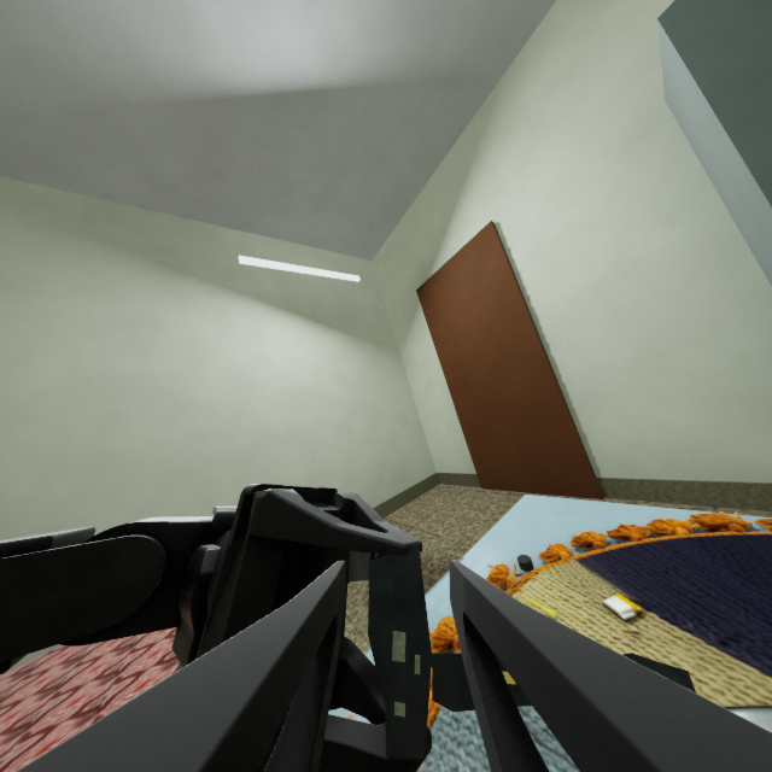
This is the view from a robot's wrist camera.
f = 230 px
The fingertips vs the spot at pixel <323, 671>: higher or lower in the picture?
The fingertips are higher in the picture.

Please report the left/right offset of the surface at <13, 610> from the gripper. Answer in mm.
Just about 185mm left.

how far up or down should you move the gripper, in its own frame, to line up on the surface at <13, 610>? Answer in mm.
It's 39mm down in the gripper's frame.

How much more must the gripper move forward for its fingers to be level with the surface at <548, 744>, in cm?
It's 6.2cm.

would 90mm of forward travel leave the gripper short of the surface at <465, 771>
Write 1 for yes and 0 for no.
0

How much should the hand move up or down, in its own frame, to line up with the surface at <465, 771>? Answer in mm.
The gripper should go 160mm down.

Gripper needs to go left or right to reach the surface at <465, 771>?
right

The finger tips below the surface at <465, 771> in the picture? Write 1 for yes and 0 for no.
0.

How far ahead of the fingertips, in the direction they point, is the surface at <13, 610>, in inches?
Something like 1.2in.

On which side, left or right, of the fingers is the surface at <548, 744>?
Right, as far as I can tell.

